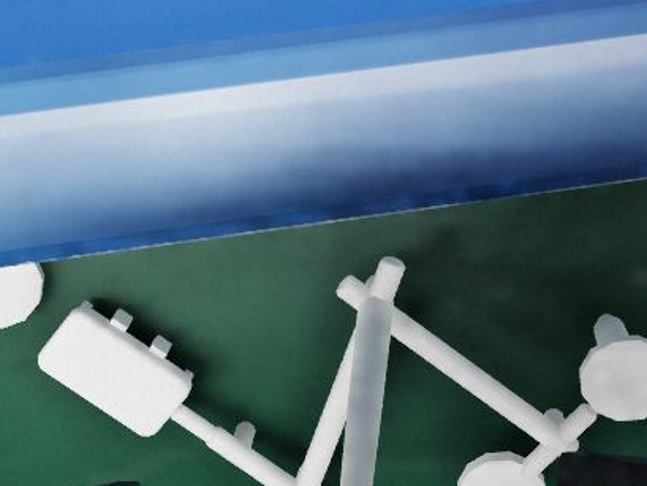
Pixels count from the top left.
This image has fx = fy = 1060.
1. Please compute the straight-line distance between the surface at (402,301) and the surface at (424,119).
~9.5 cm
2. Quick one: depth of the surface at (138,167)?
~9.0 cm
3. How far is the surface at (402,301) from me, looking through this camera?
~18.5 cm
